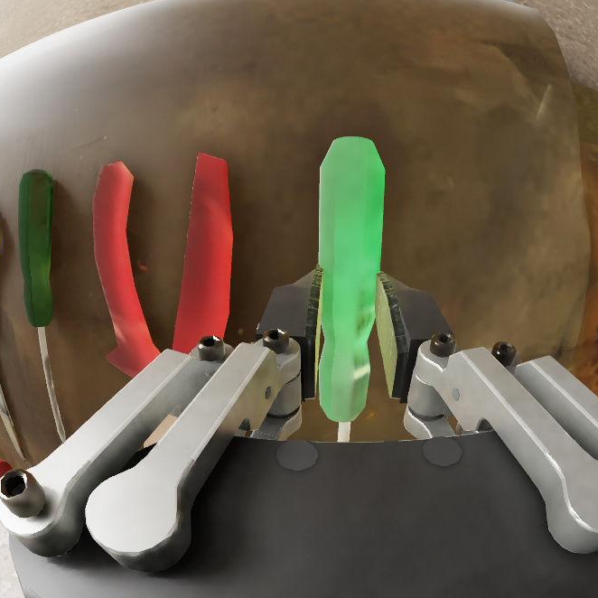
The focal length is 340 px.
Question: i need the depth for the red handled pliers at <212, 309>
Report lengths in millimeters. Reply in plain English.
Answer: It's about 165 millimeters away.

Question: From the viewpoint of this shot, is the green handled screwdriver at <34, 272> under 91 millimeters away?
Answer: no

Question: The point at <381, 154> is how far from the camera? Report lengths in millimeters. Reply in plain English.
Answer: About 151 millimeters.

